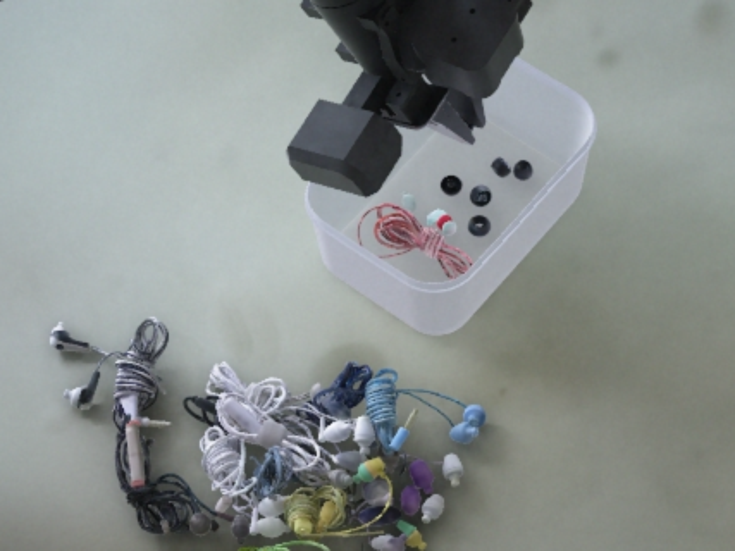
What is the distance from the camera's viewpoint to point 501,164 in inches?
57.85

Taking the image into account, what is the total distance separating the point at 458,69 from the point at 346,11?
7.0 centimetres

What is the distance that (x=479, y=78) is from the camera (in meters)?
1.285

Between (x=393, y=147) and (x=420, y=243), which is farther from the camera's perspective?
(x=420, y=243)

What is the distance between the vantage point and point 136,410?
1389 mm

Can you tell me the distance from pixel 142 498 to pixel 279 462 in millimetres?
90

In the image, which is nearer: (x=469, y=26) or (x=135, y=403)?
(x=469, y=26)

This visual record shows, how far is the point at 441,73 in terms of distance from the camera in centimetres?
129.9

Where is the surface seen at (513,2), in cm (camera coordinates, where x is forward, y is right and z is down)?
(129.1, 8.0, -14.8)

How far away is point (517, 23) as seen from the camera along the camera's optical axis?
129.2 cm

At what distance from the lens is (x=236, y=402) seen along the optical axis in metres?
1.361

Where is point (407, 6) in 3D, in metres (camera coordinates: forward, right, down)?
(1.302, 0.022, -0.148)

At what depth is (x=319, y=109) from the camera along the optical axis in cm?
133.9

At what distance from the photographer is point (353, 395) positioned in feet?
4.481

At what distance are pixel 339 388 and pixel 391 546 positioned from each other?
96mm

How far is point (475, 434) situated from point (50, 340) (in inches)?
10.39
